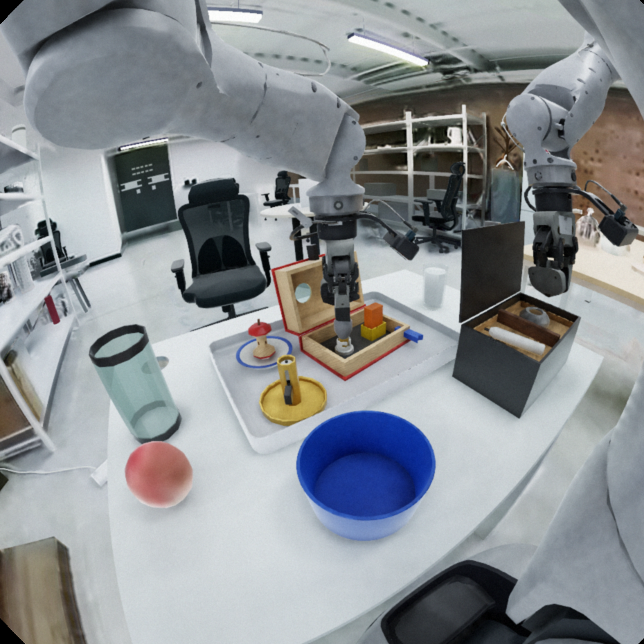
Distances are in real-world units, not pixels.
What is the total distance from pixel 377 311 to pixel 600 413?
157.5 centimetres

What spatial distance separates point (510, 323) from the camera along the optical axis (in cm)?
41.6

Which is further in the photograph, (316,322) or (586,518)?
(316,322)

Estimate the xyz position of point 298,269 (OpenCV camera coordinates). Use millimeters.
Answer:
(-39, -85, 496)

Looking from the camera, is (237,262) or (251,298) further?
(237,262)

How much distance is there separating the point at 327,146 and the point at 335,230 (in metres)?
0.12

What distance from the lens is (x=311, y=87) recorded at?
0.23m

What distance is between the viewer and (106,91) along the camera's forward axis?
8.8 cm

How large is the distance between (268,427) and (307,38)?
436mm

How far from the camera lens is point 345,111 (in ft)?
0.99

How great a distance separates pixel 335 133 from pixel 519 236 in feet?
1.15

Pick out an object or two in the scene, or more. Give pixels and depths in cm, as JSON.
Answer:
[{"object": "case", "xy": [476, 361], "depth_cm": 38.9}, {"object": "black office chair", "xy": [232, 282], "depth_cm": 188.7}, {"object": "blue container", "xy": [352, 451], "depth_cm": 32.7}, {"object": "candlestick", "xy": [308, 392], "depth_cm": 42.9}]

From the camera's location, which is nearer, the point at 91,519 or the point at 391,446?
the point at 391,446

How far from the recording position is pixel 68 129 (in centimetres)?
9.9

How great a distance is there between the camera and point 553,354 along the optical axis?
32.7 cm

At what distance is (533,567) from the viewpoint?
0.405 feet

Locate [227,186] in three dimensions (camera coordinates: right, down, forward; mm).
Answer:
(-672, -952, 1952)

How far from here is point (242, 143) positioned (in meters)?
0.23
